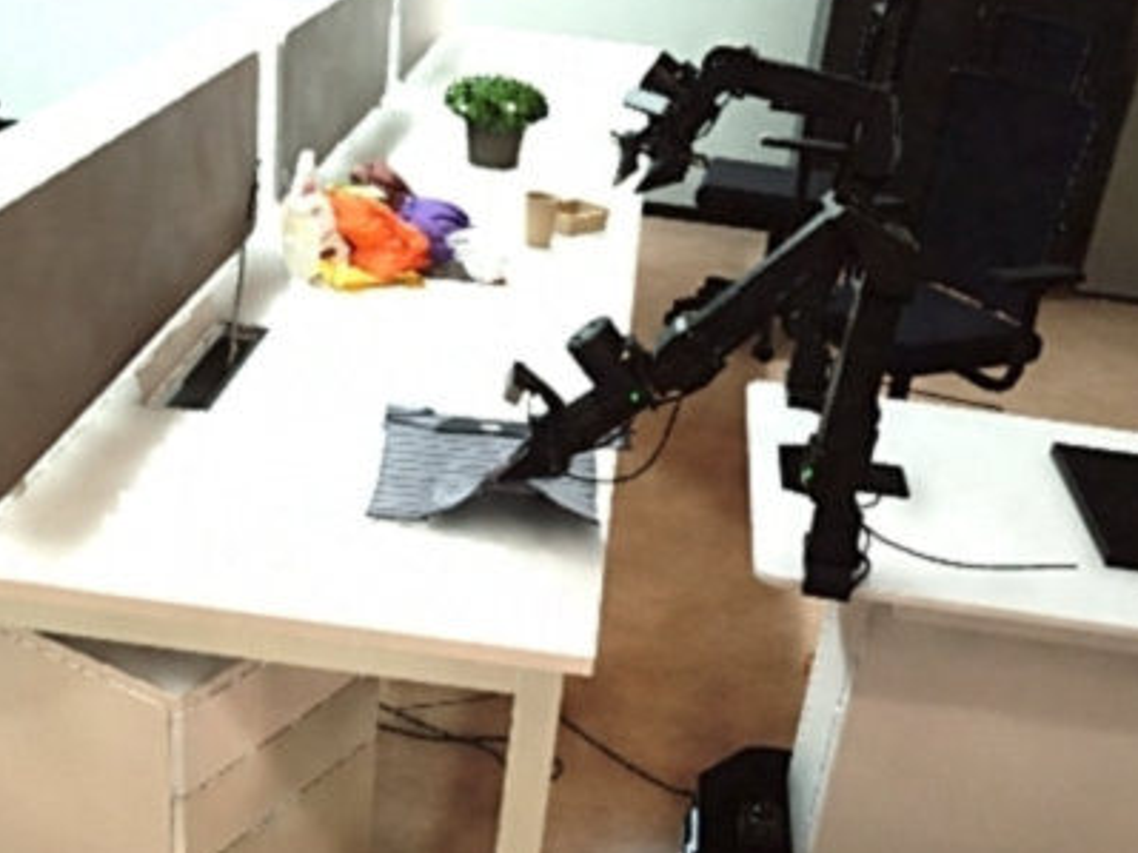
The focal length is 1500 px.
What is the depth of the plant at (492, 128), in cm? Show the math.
Real span ≈ 20.5 cm
Edges: (484, 168), (503, 74)
Span in the image = sqrt((503 - 484)^2 + (168 - 74)^2) = 96 px
Distance from the camera = focal length * real span / span in the image = 1500 * 20.5 / 96 = 320.3 cm
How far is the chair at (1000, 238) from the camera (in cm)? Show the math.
Real span ≈ 86.4 cm
Edges: (974, 385), (1041, 14)
Span in the image = sqrt((1041 - 974)^2 + (385 - 14)^2) = 377 px
Distance from the camera = focal length * real span / span in the image = 1500 * 86.4 / 377 = 343.8 cm
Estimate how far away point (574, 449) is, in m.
1.73
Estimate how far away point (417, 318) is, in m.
2.48
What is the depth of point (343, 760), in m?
2.05
